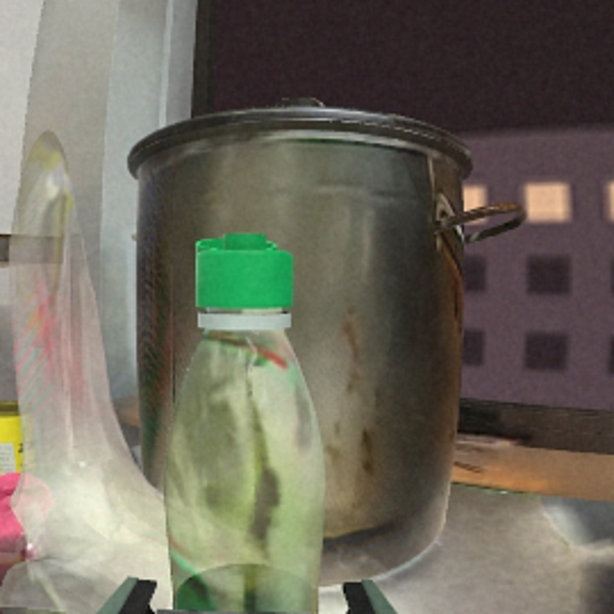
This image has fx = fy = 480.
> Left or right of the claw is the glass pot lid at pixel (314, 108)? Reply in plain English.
Relative to the gripper, the glass pot lid at pixel (314, 108) is on the right.
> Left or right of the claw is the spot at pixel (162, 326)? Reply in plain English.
Relative to the gripper, the spot at pixel (162, 326) is on the left.
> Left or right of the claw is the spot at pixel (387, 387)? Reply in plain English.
Relative to the gripper, the spot at pixel (387, 387) is on the right.
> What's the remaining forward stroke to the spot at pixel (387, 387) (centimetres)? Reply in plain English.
The forward offset of the spot at pixel (387, 387) from the gripper's fingertips along the gripper's pointing direction is 11.8 cm.
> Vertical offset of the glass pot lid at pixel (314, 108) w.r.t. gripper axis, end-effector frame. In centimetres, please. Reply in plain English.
In gripper coordinates, the vertical delta from the gripper's pointing axis to the glass pot lid at pixel (314, 108) is 25.0 cm up.
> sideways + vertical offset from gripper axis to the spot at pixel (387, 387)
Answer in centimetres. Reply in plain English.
The sideways and vertical offset from the gripper's axis to the spot at pixel (387, 387) is 8.7 cm right and 8.0 cm up.
